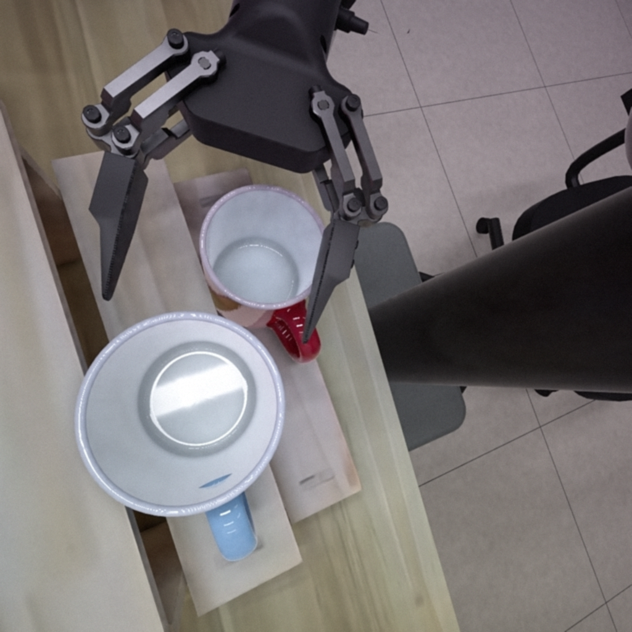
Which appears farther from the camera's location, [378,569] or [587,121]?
[587,121]

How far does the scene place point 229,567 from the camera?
0.756 ft

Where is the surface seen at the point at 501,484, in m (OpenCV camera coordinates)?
(0.598, 0.544, 1.220)

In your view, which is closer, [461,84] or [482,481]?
[482,481]

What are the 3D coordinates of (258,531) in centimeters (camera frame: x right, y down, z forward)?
(-3.6, 13.5, 23.7)

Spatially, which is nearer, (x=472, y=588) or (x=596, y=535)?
(x=472, y=588)

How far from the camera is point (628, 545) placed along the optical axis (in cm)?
130.0

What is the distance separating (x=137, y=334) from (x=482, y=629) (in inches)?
57.79

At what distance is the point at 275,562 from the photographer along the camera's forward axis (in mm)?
237

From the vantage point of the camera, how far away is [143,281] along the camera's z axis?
0.244 meters

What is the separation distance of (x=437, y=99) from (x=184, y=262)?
147.7 cm

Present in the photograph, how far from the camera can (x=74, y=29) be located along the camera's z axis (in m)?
0.366

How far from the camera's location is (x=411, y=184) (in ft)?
4.303

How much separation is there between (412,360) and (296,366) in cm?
16.6

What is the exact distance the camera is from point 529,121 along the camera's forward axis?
4.881 ft

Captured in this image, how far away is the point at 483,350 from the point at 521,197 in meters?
1.365

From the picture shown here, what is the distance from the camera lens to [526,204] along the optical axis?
4.658 feet

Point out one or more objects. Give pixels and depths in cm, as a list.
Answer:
- light blue mug (168, 451): 22.1 cm
